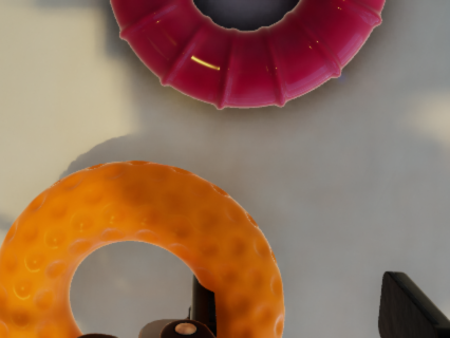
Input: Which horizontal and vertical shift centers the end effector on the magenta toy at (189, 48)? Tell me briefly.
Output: Approximately 0.034 m to the left and 0.077 m up.
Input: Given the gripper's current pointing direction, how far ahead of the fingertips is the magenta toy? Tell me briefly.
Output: About 0.016 m.
